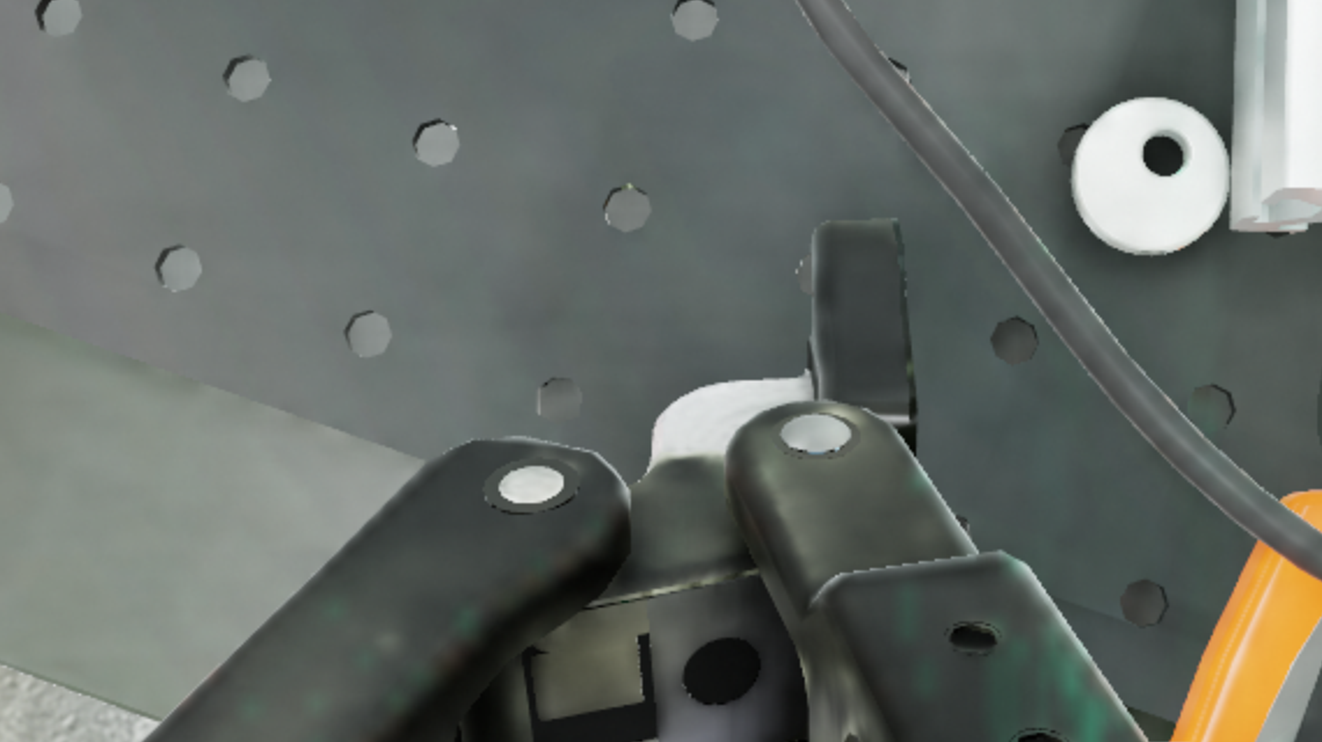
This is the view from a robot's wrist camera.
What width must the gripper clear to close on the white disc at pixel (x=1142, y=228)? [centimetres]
About 1.9 centimetres
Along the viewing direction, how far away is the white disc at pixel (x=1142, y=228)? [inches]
About 8.6 inches
